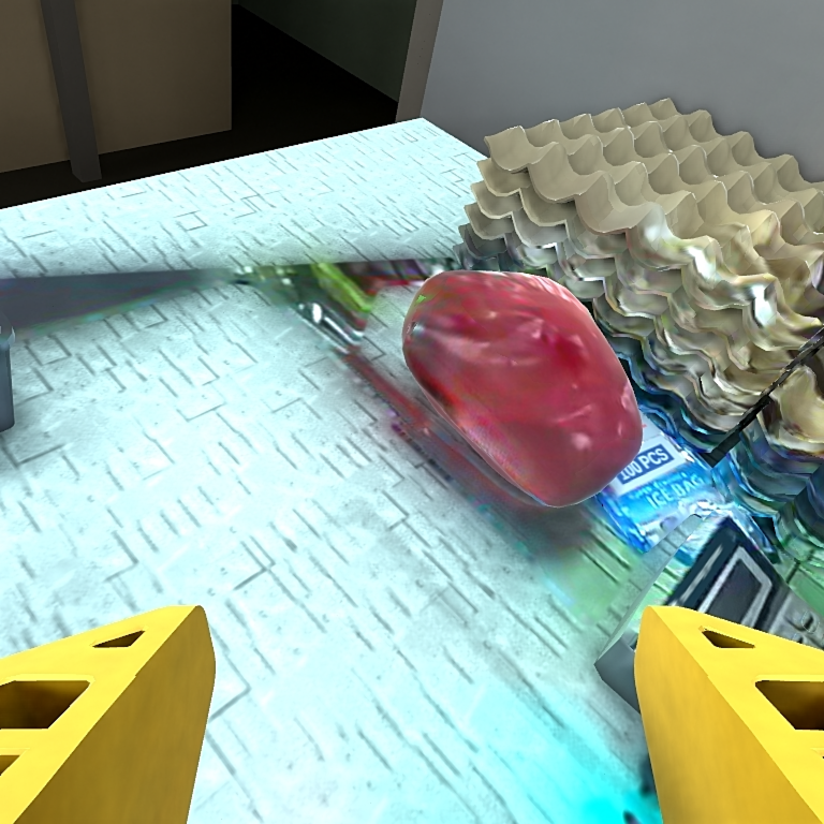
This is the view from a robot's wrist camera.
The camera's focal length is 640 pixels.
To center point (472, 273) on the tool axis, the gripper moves 3.1 centimetres to the right and 5.0 centimetres down.
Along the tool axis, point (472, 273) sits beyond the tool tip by 36.4 centimetres.
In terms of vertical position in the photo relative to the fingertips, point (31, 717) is further down.
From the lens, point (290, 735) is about 30.9 centimetres away.
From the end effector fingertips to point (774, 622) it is 37.9 centimetres.
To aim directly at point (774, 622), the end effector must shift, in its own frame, down.
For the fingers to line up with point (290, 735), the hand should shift 6.3 centimetres to the left.
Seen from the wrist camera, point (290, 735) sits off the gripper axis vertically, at 21.1 centimetres down.
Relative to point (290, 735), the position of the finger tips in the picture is higher.
